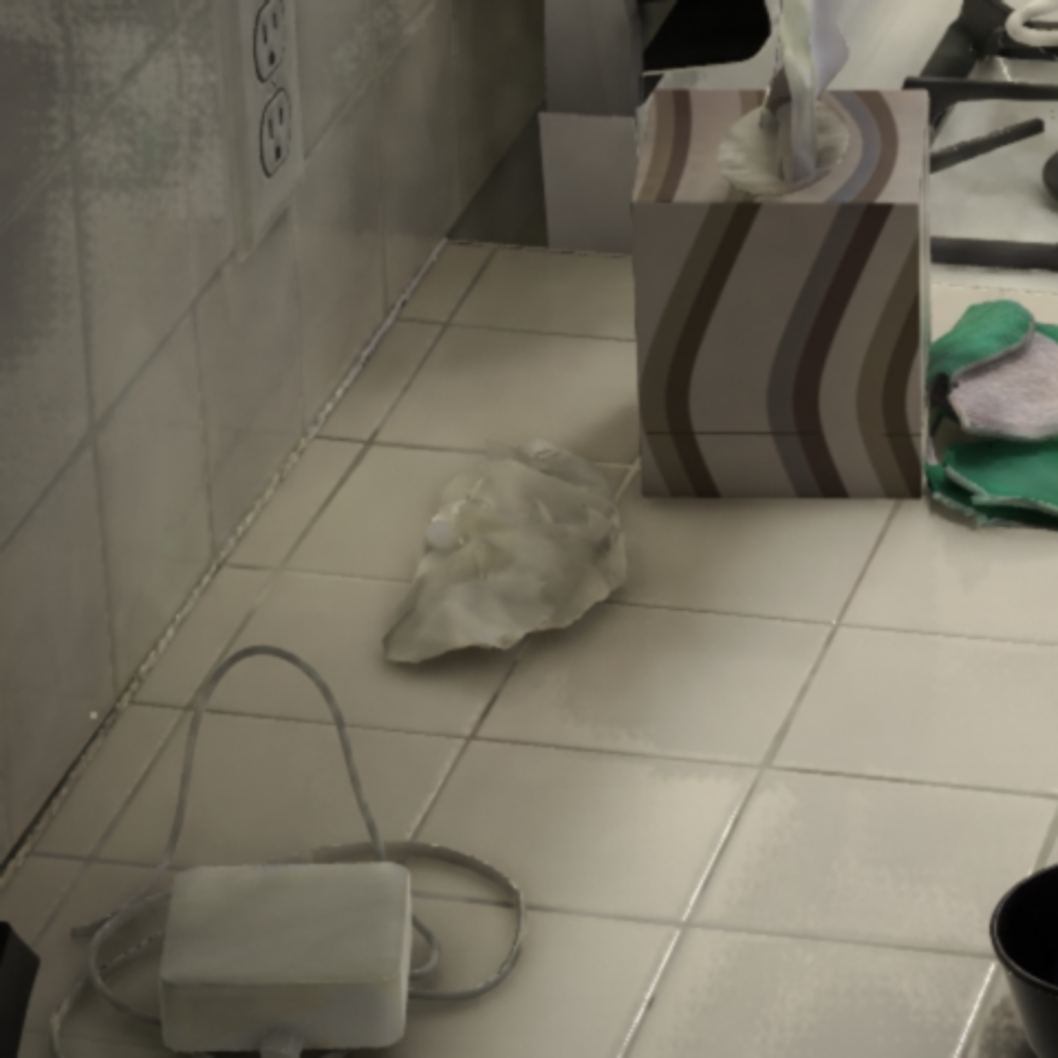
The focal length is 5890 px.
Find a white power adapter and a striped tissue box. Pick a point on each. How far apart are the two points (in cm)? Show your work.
White power adapter: pixel (263, 929), depth: about 196.9 cm
Striped tissue box: pixel (794, 294), depth: about 227.3 cm
Gap across the image: about 28.5 cm
Depth gap = 227.3 - 196.9 = 30.4 cm
Distance = sqrt(gap across the image^2 + depth gap^2) = sqrt(28.5^2 + 30.4^2) = 41.7 cm
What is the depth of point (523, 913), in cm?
203.0
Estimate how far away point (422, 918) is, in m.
2.04
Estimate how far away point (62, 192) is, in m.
2.08
